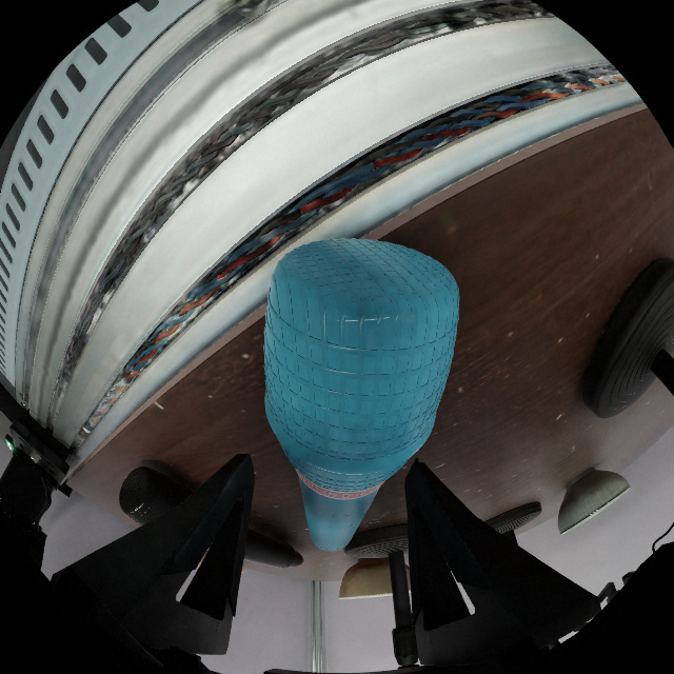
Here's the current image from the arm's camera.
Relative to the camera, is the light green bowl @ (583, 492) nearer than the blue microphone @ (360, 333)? No
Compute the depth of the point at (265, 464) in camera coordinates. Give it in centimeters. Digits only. 13.7
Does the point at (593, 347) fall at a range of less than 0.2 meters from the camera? Yes
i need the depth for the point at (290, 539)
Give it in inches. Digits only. 9.3
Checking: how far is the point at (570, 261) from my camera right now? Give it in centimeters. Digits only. 7.4
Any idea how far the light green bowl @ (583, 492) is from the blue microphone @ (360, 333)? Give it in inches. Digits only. 14.4
